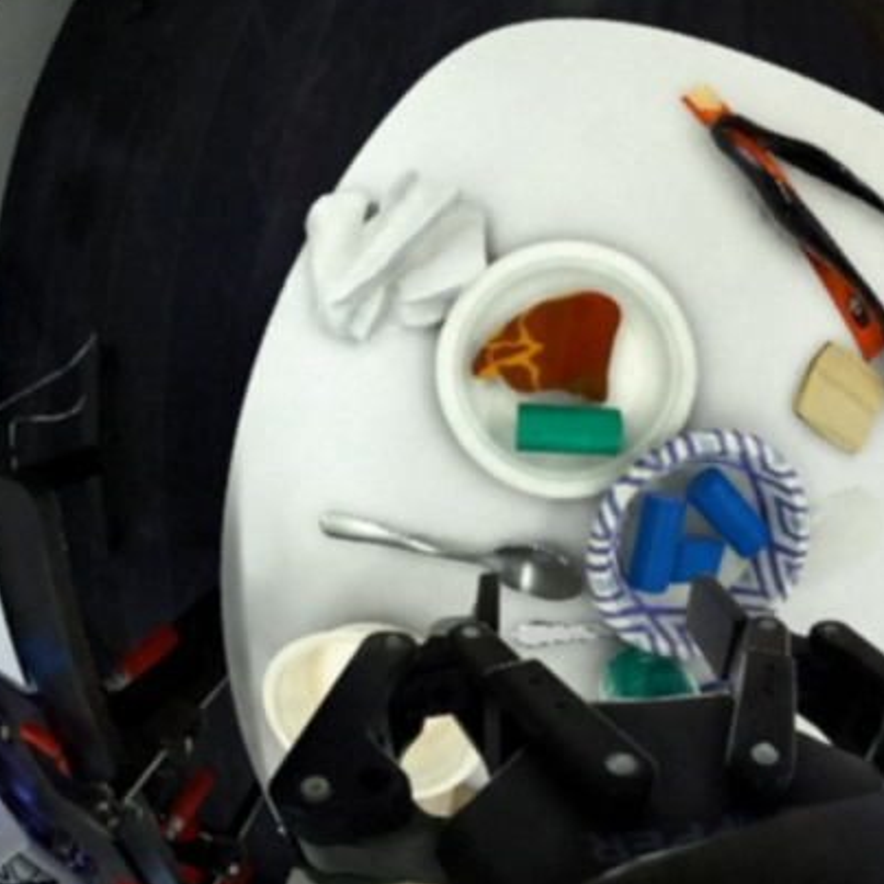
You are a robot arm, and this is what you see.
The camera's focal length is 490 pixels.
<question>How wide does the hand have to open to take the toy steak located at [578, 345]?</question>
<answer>7.0 centimetres.</answer>
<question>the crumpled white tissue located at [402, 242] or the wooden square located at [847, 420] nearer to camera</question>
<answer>The crumpled white tissue.</answer>
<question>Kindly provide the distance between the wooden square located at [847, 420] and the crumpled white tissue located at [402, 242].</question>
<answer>30.9 centimetres.</answer>
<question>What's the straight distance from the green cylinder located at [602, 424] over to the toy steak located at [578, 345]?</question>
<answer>4.8 centimetres.</answer>
